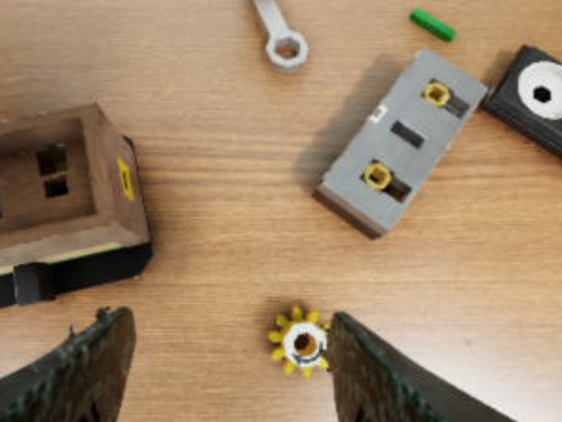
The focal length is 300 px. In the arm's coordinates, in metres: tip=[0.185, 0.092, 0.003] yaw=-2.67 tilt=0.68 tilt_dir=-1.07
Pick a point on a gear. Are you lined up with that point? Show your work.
Gear: at (318, 345)
Going straight down, the gripper lands at: (238, 309)
Gap right in the picture ~ 0.045 m
Gap up in the picture ~ -0.016 m
Picture right, in the arm's axes = (cos(yaw), sin(yaw)) = (cos(-2.67), sin(-2.67)) = (-0.891, -0.454)
Picture up, in the arm's axes = (-sin(yaw), cos(yaw)) = (0.454, -0.891)
Move = gap right * picture right + gap up * picture up = 0.045 * (-0.891, -0.454) + (-0.016) * (0.454, -0.891) = (-0.047, -0.006) m
Goal = tip + move = (0.185, 0.092) + (-0.047, -0.006) = (0.138, 0.086) m
Length of the move = sqrt((-0.047)**2 + (-0.006)**2) = 0.047 m
Lined up (within 0.02 m)? 0.047 >= 0.02, so no
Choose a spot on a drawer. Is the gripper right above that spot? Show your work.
Drawer: at (40, 286)
Going straight down, the gripper lands at: (238, 309)
Gap right in the picture ~ -0.113 m
Gap up in the picture ~ 0.013 m
Picture right, in the arm's axes = (cos(yaw), sin(yaw)) = (cos(-2.67), sin(-2.67)) = (-0.891, -0.454)
Picture up, in the arm's axes = (-sin(yaw), cos(yaw)) = (0.454, -0.891)
Move = gap right * picture right + gap up * picture up = -0.113 * (-0.891, -0.454) + 0.013 * (0.454, -0.891) = (0.107, 0.040) m
Goal = tip + move = (0.185, 0.092) + (0.107, 0.040) = (0.292, 0.132) m
Length of the move = sqrt(0.107**2 + 0.040**2) = 0.114 m
Lined up (within 0.02 m)? 0.114 >= 0.02, so no
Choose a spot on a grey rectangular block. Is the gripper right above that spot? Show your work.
Grey rectangular block: at (382, 141)
Going straight down, the gripper lands at: (238, 309)
Gap right in the picture ~ 0.084 m
Gap up in the picture ~ 0.103 m
Picture right, in the arm's axes = (cos(yaw), sin(yaw)) = (cos(-2.67), sin(-2.67)) = (-0.891, -0.454)
Picture up, in the arm's axes = (-sin(yaw), cos(yaw)) = (0.454, -0.891)
Move = gap right * picture right + gap up * picture up = 0.084 * (-0.891, -0.454) + 0.103 * (0.454, -0.891) = (-0.028, -0.130) m
Goal = tip + move = (0.185, 0.092) + (-0.028, -0.130) = (0.157, -0.038) m
Length of the move = sqrt((-0.028)**2 + (-0.130)**2) = 0.133 m
Lined up (within 0.02 m)? 0.133 >= 0.02, so no
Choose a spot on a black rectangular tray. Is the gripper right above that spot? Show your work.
Black rectangular tray: at (559, 128)
Going straight down, the gripper lands at: (238, 309)
Gap right in the picture ~ 0.207 m
Gap up in the picture ~ 0.122 m
Picture right, in the arm's axes = (cos(yaw), sin(yaw)) = (cos(-2.67), sin(-2.67)) = (-0.891, -0.454)
Picture up, in the arm's axes = (-sin(yaw), cos(yaw)) = (0.454, -0.891)
Move = gap right * picture right + gap up * picture up = 0.207 * (-0.891, -0.454) + 0.122 * (0.454, -0.891) = (-0.129, -0.203) m
Goal = tip + move = (0.185, 0.092) + (-0.129, -0.203) = (0.056, -0.111) m
Length of the move = sqrt((-0.129)**2 + (-0.203)**2) = 0.241 m
Lined up (within 0.02 m)? 0.241 >= 0.02, so no
